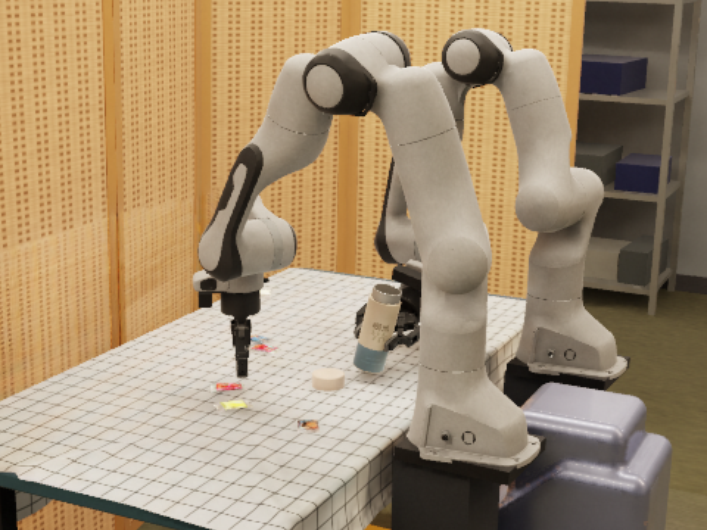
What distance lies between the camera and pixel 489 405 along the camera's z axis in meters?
1.984

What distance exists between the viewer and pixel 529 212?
2312mm

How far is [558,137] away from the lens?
2.354 meters

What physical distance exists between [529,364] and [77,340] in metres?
1.092

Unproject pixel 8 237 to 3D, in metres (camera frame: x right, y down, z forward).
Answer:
(-0.737, -0.058, 2.617)

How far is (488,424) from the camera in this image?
196.7cm

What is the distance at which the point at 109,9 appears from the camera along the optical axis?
9.238ft

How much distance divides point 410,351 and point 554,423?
1.653 feet

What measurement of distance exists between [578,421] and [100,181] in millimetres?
1320

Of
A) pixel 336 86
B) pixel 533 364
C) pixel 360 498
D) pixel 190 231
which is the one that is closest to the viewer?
pixel 336 86

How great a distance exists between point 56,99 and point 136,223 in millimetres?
451

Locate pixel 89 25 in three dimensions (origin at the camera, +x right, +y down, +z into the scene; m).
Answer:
(-0.594, -0.538, 2.764)

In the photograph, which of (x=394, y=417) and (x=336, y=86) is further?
(x=394, y=417)

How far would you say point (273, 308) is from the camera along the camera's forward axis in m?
2.863

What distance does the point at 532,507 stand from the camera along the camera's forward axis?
2.162 metres

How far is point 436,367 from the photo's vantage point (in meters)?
1.988

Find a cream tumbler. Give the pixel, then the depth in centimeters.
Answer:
[370,351], 236.4 centimeters

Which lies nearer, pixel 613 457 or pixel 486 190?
pixel 613 457
